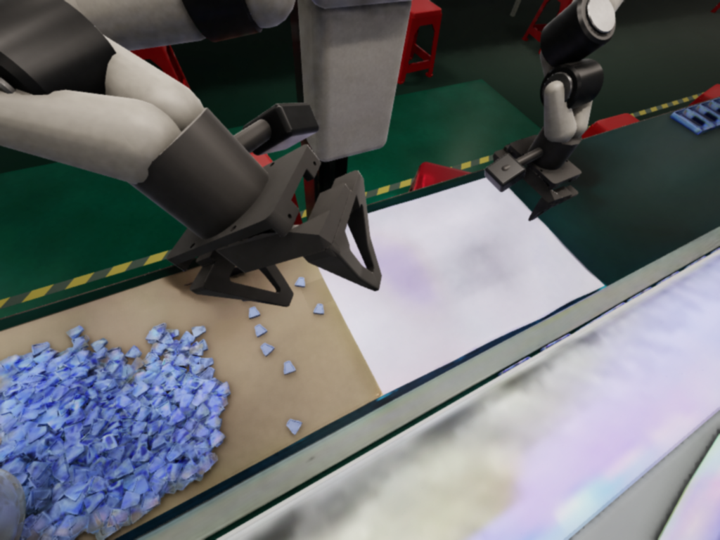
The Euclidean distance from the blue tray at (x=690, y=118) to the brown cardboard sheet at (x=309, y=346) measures 1528 mm.
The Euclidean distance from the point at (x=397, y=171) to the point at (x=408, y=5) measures 1562 mm.
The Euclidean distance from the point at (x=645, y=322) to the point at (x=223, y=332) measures 577 mm.
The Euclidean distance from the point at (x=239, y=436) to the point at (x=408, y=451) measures 488 mm.
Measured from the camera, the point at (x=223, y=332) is 566 mm away.
